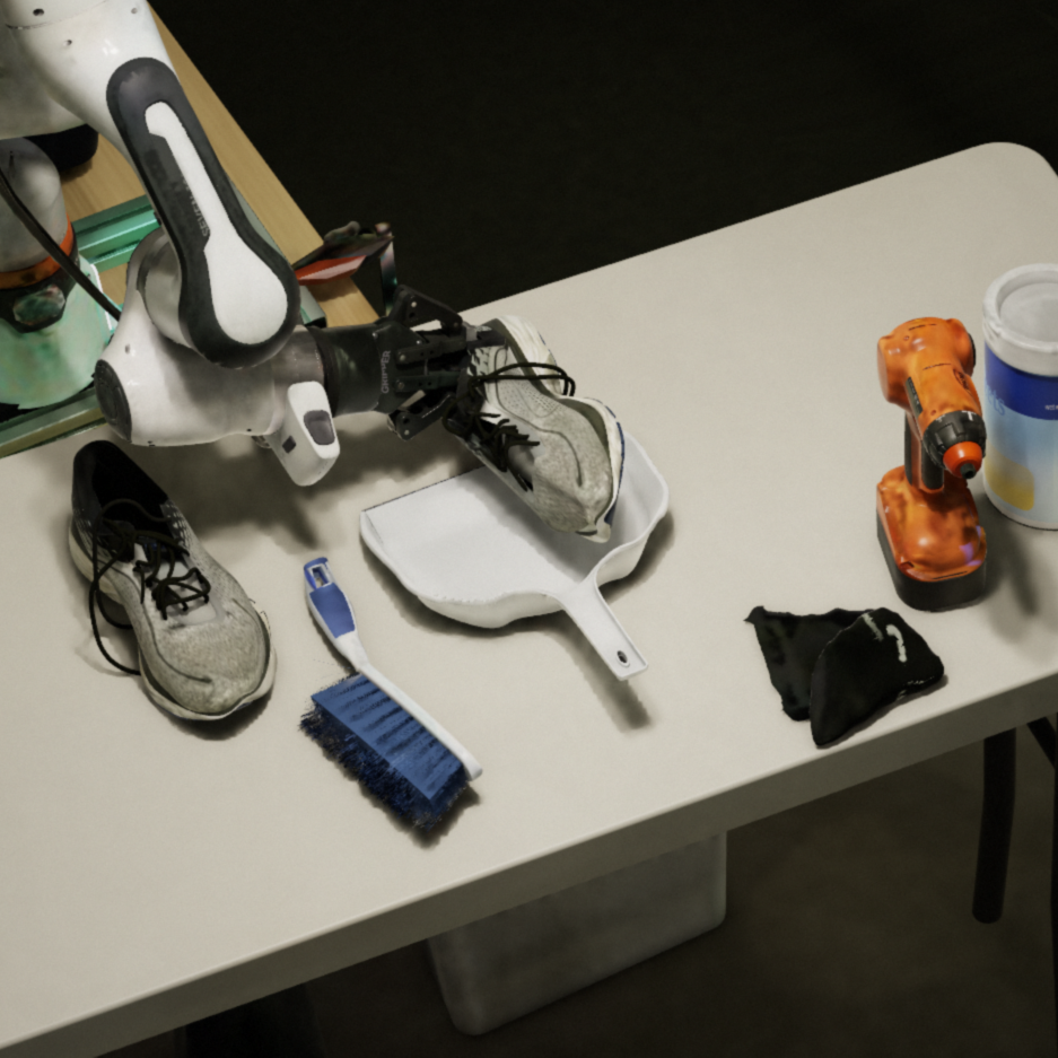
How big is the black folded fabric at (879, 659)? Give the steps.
Real span ≈ 10.9 cm
Endpoints: (810, 699), (921, 636)
Span in pixels = √((921 - 810)² + (699 - 636)²) = 128 px
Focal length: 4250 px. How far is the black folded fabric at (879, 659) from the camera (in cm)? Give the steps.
Distance from the camera = focal length · real span / span in pixels = 4250 · 10.9 / 128 = 361.9 cm
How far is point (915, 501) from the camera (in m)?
3.514
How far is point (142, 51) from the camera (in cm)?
333.6
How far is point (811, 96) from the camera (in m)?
5.268
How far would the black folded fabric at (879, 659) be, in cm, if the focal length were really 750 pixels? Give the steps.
Distance from the camera = focal length · real span / span in pixels = 750 · 10.9 / 128 = 63.9 cm
